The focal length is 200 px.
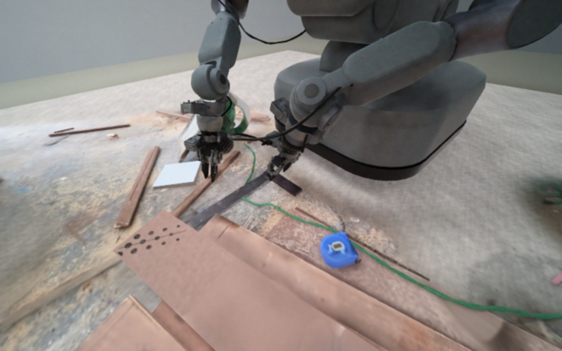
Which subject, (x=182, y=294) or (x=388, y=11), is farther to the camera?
(x=388, y=11)

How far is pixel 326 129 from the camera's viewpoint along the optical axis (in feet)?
1.30

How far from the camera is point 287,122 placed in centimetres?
44.4

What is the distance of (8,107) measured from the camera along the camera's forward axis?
1333 millimetres

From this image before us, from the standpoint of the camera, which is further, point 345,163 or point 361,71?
point 345,163

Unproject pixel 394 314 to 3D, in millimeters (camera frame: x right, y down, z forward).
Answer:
(184, 225, 320)

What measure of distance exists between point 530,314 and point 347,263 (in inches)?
12.66

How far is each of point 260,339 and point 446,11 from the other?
3.184 feet

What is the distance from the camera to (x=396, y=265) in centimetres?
40.8

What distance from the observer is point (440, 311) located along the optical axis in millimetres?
344

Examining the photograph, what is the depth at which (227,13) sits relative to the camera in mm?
612

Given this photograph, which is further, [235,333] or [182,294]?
[182,294]

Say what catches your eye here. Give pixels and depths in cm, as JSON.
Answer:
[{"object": "green cord", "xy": [435, 291], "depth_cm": 36.3}, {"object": "blue tape measure", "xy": [334, 250], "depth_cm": 40.4}, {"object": "thin brown batten", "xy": [180, 210], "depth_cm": 57.2}, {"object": "dark grey try square", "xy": [255, 184], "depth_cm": 64.5}, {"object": "white square panel", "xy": [184, 177], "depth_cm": 67.3}, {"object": "reddish-brown batten", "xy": [118, 222], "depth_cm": 55.1}]

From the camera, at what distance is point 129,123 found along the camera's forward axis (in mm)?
1027

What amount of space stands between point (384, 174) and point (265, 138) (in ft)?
1.29

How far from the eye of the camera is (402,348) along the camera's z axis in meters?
0.29

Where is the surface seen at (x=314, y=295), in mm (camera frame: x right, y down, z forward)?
(58, 210, 347)

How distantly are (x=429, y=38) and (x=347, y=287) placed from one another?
0.44 meters
